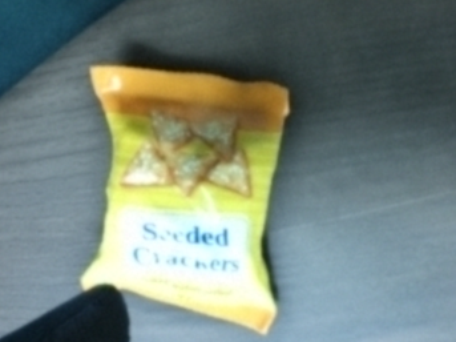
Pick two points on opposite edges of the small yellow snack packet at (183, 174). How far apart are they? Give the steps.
Real size: about 7.6 cm
Edges: (176, 304), (190, 73)
Size in pixels = sqrt((190 - 176)^2 + (304 - 73)^2) = 231 px
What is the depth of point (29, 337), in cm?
6.5
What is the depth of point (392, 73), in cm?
16.7
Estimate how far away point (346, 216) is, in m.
0.17
